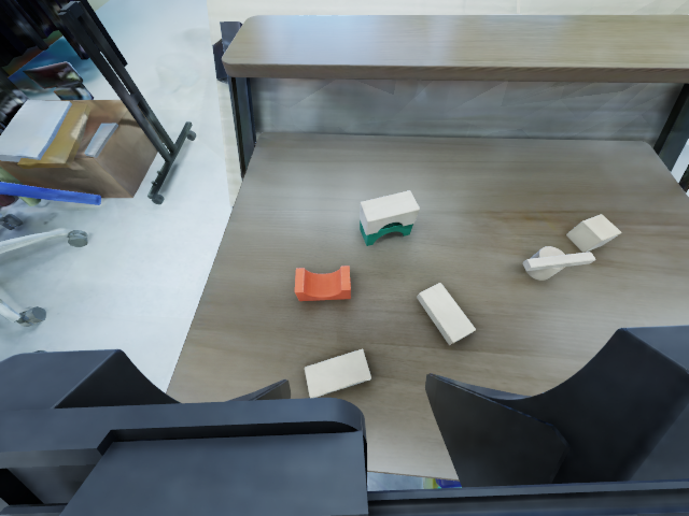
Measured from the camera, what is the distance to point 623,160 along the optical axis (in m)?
0.407

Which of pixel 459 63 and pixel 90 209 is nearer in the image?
pixel 459 63

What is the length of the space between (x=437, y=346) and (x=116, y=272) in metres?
1.354

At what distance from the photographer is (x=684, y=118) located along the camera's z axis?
38.9cm

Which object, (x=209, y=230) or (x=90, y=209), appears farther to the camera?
(x=90, y=209)

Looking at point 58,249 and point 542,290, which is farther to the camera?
point 58,249

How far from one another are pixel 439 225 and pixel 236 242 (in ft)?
0.887

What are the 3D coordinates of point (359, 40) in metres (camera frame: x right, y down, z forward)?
(0.019, -0.283, 0.348)

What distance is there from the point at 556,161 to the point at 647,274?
0.640ft

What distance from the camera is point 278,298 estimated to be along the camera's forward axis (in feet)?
1.025

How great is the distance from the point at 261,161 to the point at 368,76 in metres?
0.204

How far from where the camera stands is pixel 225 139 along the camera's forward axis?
477 mm

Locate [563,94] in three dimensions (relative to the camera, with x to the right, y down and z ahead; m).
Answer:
(0.336, -0.252, 0.411)

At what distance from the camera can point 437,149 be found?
0.431 meters

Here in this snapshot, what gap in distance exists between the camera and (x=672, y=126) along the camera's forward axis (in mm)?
395

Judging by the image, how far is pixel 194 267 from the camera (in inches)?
44.65

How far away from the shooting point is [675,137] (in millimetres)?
400
